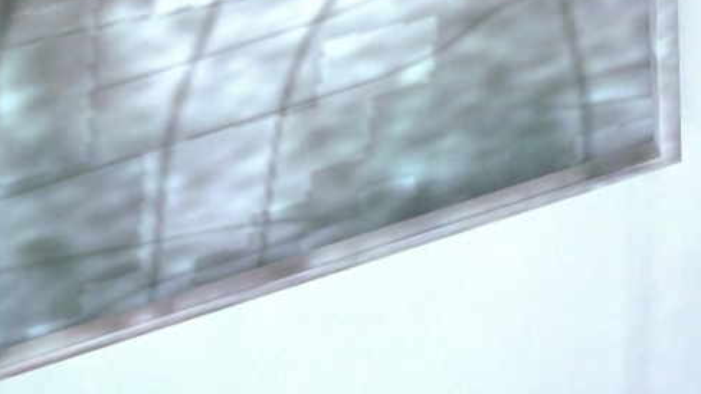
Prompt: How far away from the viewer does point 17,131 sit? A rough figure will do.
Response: 1.9 meters

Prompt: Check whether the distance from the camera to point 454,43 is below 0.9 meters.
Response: no

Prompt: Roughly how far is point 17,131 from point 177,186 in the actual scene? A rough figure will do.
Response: 0.1 meters

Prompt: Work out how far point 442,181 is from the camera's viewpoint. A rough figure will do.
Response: 2.0 meters

